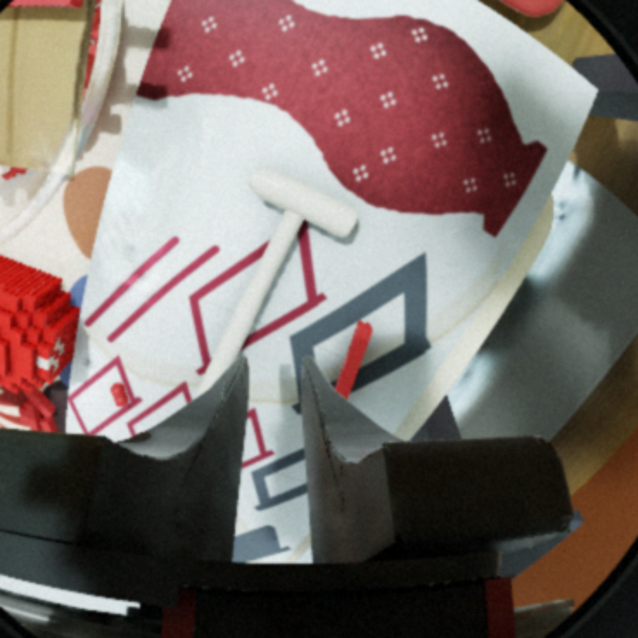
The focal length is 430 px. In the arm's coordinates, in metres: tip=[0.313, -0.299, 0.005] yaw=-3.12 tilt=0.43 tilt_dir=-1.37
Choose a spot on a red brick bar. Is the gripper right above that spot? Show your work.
Red brick bar: pixel (344, 376)
Spot straight below the gripper: (288, 286)
Gap right in the picture: about 0.029 m
Gap up in the picture: about -0.045 m
Picture right, in the arm's axes = (cos(yaw), sin(yaw)) = (cos(-3.12), sin(-3.12)) = (-1.000, -0.022)
Picture up, in the arm's axes = (-sin(yaw), cos(yaw)) = (0.022, -1.000)
Move = gap right * picture right + gap up * picture up = 0.029 * (-1.000, -0.022) + (-0.045) * (0.022, -1.000) = (-0.030, 0.044) m
Target = tip + move = (0.313, -0.299) + (-0.030, 0.044) = (0.283, -0.255) m
Distance to move = sqrt((-0.030)^2 + 0.044^2) = 0.053 m
Lined up (within 0.02 m)? 0.053 >= 0.02, so no
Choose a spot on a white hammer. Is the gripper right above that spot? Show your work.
White hammer: pixel (272, 184)
Spot straight below the gripper: (288, 286)
Gap right in the picture: about -0.005 m
Gap up in the picture: about 0.049 m
Picture right, in the arm's axes = (cos(yaw), sin(yaw)) = (cos(-3.12), sin(-3.12)) = (-1.000, -0.022)
Picture up, in the arm's axes = (-sin(yaw), cos(yaw)) = (0.022, -1.000)
Move = gap right * picture right + gap up * picture up = -0.005 * (-1.000, -0.022) + 0.049 * (0.022, -1.000) = (0.006, -0.049) m
Target = tip + move = (0.313, -0.299) + (0.006, -0.049) = (0.319, -0.348) m
Distance to move = sqrt(0.006^2 + (-0.049)^2) = 0.049 m
Lined up (within 0.02 m)? 0.049 >= 0.02, so no
